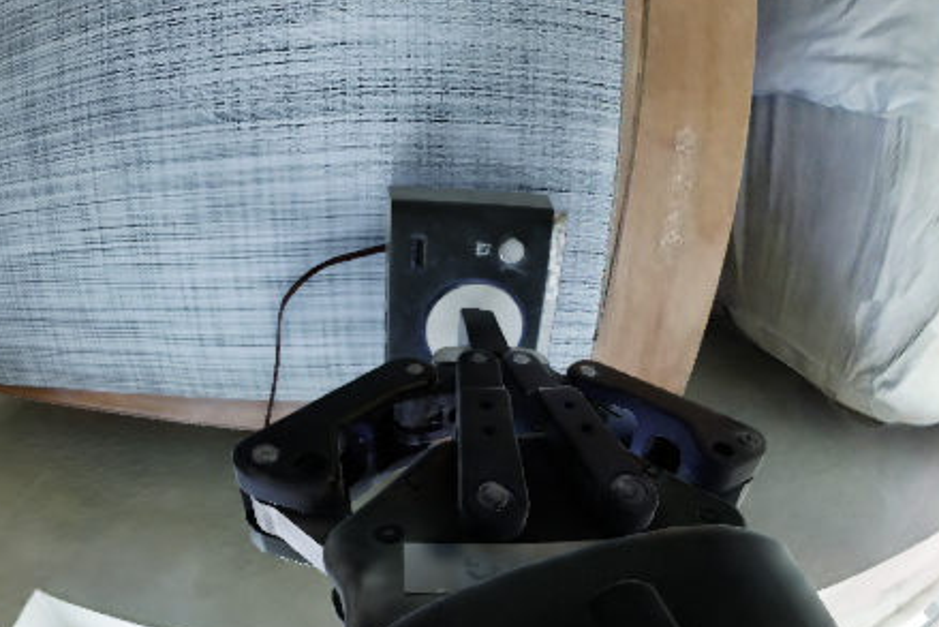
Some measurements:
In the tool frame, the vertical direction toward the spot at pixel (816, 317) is down.
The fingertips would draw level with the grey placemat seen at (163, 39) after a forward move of 8.4 cm.
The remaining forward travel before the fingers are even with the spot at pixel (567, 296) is 8.2 cm.
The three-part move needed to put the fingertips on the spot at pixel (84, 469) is 30.0 cm left, 17.2 cm down and 9.8 cm forward.
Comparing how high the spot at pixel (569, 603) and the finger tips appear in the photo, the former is lower.
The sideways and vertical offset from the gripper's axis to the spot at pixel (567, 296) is 6.6 cm right and 1.6 cm down.
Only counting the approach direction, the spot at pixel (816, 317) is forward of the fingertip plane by 16.3 cm.
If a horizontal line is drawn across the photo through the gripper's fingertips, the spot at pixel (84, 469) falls below it.
